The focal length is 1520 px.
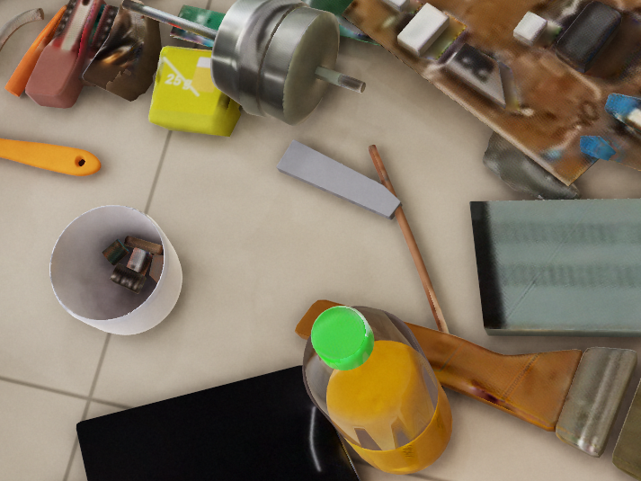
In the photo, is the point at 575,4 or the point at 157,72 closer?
the point at 575,4

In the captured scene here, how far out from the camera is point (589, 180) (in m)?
0.979

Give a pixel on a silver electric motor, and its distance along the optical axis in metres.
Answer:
[260,41], 0.968 metres

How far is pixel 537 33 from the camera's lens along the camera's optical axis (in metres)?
0.972

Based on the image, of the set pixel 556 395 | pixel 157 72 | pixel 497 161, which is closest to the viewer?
pixel 556 395

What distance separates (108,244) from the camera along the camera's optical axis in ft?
3.361

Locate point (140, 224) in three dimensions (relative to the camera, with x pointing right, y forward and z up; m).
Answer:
(-0.119, 1.005, 0.011)

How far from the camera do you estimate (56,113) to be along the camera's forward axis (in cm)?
107.6

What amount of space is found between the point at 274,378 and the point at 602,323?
0.209m

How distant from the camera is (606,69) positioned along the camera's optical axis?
97.0 cm

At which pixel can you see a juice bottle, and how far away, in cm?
(409, 418), 83.2 cm

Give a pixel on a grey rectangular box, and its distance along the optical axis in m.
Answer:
(576, 277), 0.943 m

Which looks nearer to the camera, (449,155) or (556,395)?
(556,395)

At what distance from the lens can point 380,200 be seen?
99.6 cm

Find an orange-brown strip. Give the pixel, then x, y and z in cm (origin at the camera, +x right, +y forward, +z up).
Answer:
(420,266), at (6.4, 97.9, -1.7)

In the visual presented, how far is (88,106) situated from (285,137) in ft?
0.483

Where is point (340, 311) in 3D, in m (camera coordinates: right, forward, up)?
(0.010, 0.768, -0.036)

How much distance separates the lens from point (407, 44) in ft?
3.209

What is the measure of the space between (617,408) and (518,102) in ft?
0.670

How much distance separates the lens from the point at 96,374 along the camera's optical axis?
100.9 cm

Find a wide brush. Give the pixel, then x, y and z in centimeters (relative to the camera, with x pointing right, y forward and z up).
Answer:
(545, 382), at (13.8, 93.0, -8.7)

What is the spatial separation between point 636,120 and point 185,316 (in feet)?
1.047
